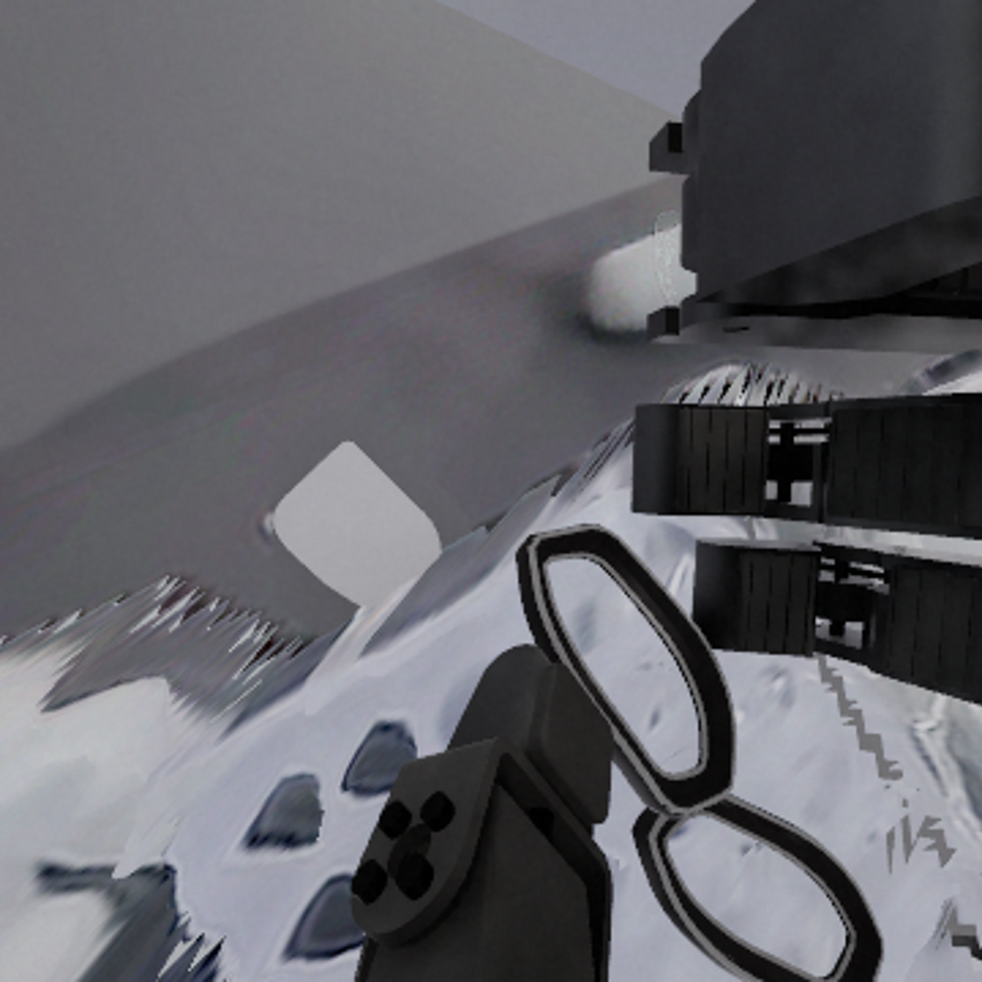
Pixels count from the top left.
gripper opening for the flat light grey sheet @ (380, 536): 4 centimetres
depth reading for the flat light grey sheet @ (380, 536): 15 centimetres
